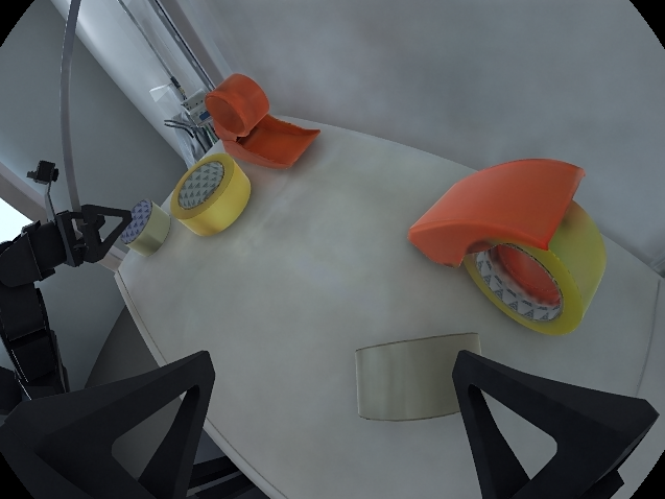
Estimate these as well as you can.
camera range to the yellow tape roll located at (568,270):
10.3 cm
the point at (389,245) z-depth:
25.8 cm
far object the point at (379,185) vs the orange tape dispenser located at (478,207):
the point at (379,185)
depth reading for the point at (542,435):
13.8 cm
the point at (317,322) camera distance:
24.4 cm
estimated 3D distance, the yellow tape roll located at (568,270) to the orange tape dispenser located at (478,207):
6.6 cm
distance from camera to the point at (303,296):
25.9 cm
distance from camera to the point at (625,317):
14.7 cm
